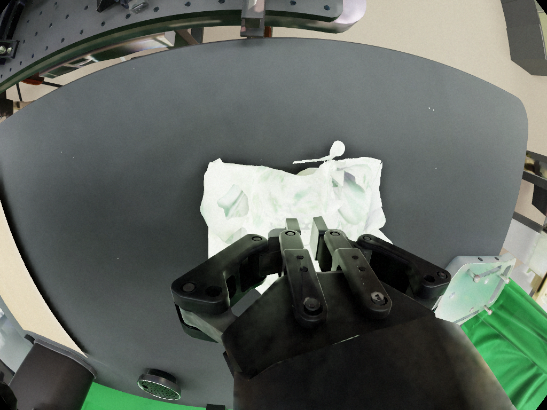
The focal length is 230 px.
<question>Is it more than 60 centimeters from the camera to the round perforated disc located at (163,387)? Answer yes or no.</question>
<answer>No.</answer>
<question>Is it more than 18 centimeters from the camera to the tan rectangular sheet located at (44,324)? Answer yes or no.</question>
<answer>Yes.</answer>
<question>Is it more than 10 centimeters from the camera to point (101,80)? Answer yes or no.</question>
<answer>Yes.</answer>
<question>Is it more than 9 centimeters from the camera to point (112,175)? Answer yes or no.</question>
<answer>Yes.</answer>
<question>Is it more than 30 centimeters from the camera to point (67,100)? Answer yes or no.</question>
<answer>No.</answer>
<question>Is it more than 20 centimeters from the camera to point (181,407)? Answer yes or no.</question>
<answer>Yes.</answer>
